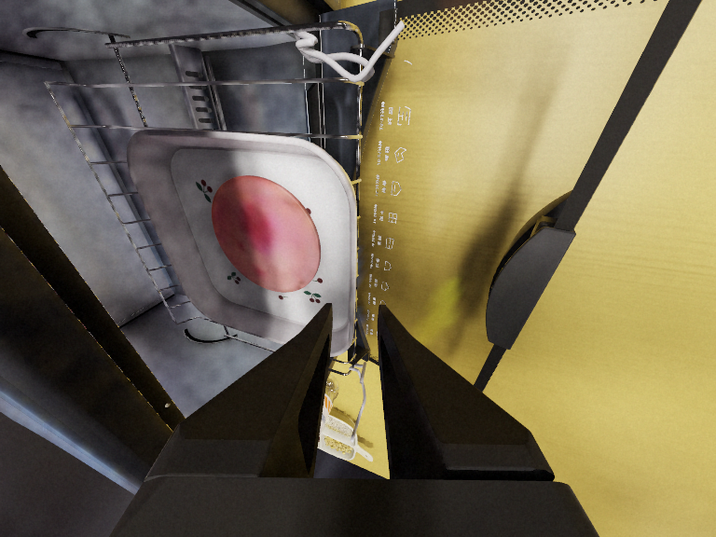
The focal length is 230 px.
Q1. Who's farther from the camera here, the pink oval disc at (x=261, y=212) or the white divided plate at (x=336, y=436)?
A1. The white divided plate.

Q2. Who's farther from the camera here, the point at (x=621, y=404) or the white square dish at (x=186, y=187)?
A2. The point at (x=621, y=404).

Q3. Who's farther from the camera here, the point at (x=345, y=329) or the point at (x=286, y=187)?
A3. The point at (x=345, y=329).

